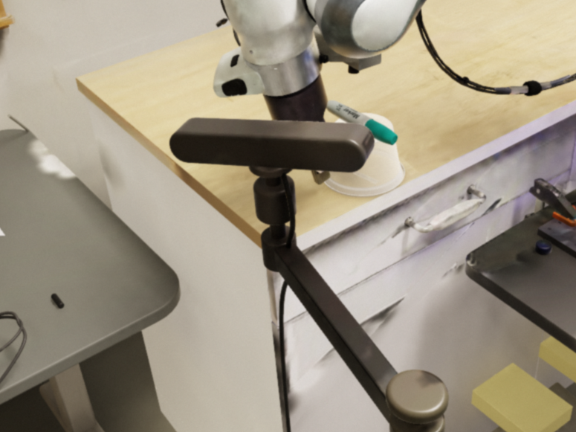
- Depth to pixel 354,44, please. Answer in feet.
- 2.7 feet.
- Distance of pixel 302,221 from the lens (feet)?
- 3.5 feet.
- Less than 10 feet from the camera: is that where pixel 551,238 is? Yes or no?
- Yes.
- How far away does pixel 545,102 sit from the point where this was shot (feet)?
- 4.2 feet.
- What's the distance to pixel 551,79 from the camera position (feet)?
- 4.4 feet.
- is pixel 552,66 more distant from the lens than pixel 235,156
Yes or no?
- Yes.
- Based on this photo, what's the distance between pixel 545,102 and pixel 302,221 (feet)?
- 1.6 feet.
